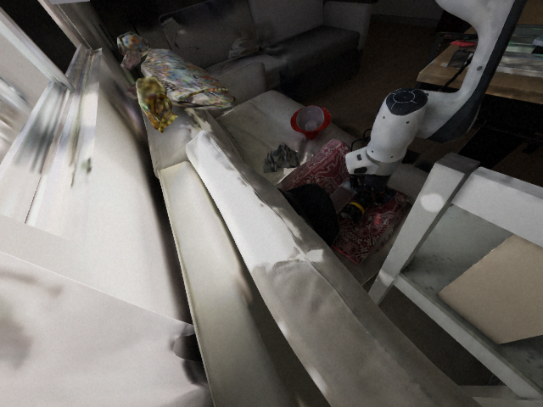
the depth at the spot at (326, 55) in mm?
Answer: Close to 1805 millimeters.
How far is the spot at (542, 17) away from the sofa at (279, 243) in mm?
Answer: Somewhere around 1298 millimeters.
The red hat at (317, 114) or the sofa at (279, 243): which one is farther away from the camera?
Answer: That would be the red hat.
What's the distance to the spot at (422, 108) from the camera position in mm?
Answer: Somewhere near 349 millimeters.
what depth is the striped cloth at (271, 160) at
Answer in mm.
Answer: 943 millimeters or so.
